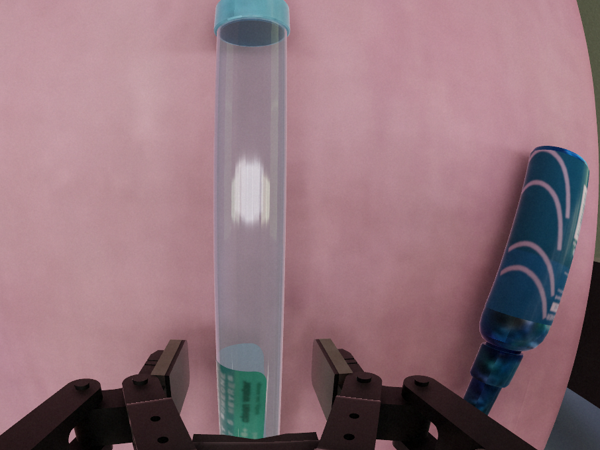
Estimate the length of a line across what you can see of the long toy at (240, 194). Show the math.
Real size: about 2.7 cm
Edge pixels: (213, 194), (286, 195)
Apparent size = sqrt((286 - 213)^2 + (195 - 194)^2) = 73 px
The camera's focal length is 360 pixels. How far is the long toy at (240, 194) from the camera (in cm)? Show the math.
Depth = focal length * real size / apparent size = 360 * 2.7 / 73 = 13.3 cm
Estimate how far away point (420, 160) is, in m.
0.160
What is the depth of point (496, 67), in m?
0.152
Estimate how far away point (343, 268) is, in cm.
16.7
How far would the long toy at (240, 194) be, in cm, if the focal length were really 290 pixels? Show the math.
Depth = focal length * real size / apparent size = 290 * 2.7 / 73 = 10.7 cm
